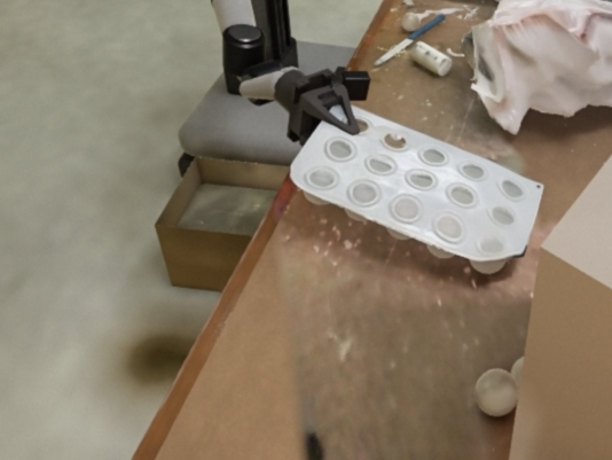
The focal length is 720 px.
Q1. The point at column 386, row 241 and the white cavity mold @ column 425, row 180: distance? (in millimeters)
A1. Around 95 millimetres.

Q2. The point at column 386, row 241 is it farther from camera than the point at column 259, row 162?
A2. No.

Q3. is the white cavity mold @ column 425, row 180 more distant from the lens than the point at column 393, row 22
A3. No.

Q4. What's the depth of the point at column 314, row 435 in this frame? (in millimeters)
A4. Around 737 millimetres.

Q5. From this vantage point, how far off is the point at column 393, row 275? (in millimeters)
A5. Around 892 millimetres.

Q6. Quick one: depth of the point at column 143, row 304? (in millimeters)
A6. Around 1530 millimetres.

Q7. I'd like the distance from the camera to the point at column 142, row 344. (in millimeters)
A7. Around 1452 millimetres.

